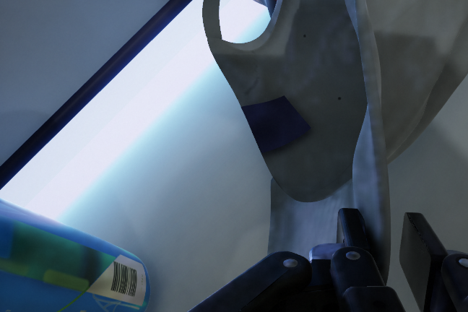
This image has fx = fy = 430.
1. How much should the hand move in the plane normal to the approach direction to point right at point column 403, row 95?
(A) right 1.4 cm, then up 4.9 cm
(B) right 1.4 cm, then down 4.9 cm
A
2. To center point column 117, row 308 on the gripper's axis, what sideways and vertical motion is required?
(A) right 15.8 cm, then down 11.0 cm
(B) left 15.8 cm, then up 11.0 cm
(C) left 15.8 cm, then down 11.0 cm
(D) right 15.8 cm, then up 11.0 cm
C
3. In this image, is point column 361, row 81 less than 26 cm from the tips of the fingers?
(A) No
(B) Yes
B
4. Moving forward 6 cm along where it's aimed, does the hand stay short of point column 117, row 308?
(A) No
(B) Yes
B
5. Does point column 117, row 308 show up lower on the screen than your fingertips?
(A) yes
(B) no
A
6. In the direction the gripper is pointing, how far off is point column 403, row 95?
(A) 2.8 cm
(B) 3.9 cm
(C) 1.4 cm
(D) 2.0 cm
B
